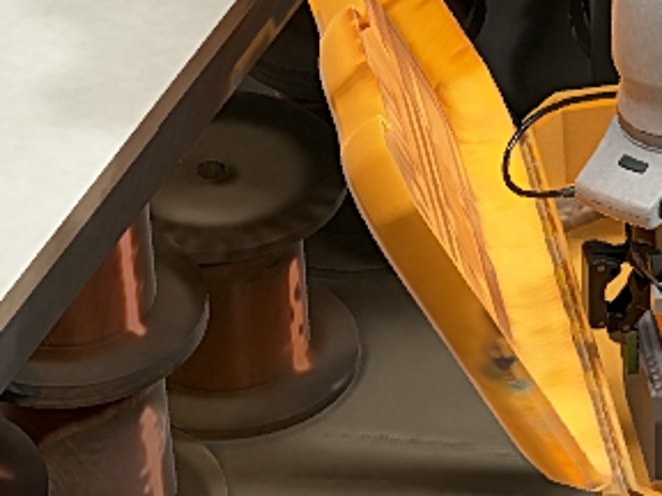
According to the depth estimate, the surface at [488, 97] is 14.3ft from the camera.
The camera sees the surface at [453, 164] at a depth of 14.0ft.
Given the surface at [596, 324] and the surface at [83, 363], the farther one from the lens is the surface at [83, 363].
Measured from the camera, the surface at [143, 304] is 17.2ft away.
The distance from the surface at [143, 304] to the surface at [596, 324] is 3.9ft.
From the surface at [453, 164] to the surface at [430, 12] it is 0.4ft.
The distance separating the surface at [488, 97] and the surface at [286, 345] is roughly 3.9ft.
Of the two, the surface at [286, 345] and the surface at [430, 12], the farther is the surface at [286, 345].
